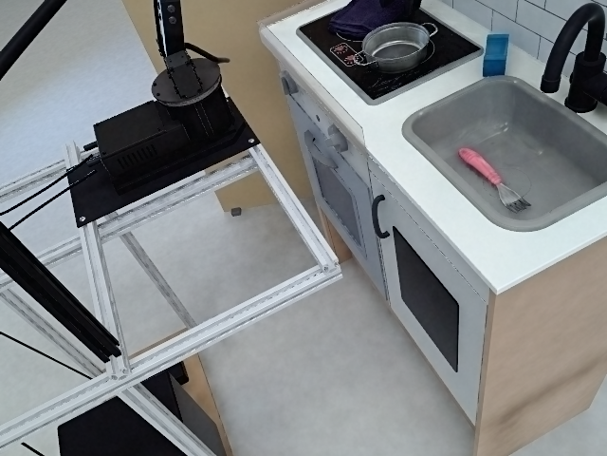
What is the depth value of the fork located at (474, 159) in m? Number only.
0.698
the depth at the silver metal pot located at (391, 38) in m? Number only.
0.816
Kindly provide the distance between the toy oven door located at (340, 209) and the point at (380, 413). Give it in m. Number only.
0.460
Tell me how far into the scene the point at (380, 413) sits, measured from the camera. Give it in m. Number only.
1.141
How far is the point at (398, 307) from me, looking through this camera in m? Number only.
0.967
